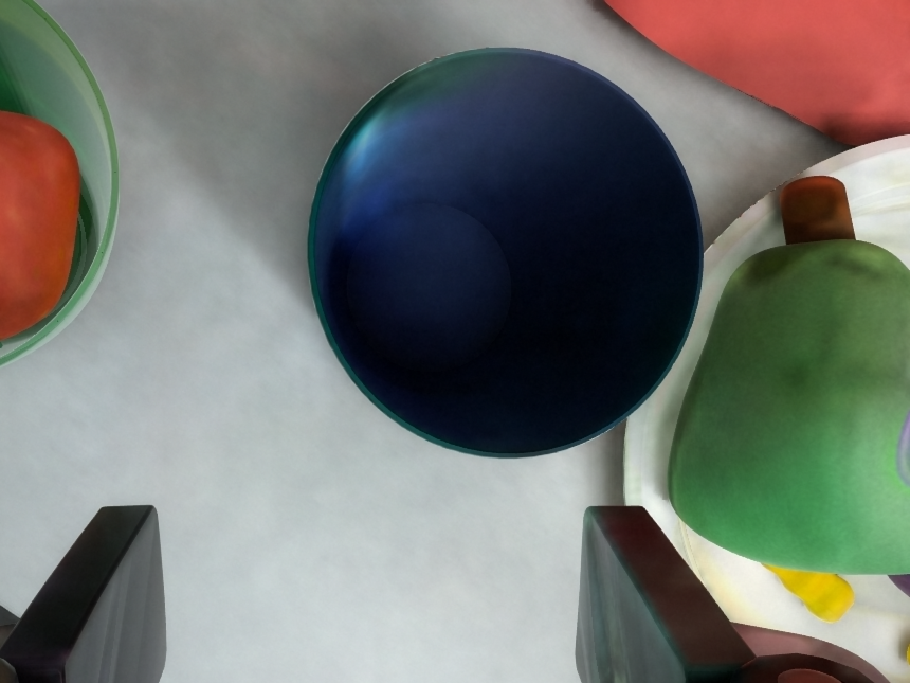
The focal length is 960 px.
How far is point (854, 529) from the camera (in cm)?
20.2
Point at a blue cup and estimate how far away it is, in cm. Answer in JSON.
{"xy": [429, 231], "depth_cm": 25.3}
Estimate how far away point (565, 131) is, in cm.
20.4
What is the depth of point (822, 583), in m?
0.270
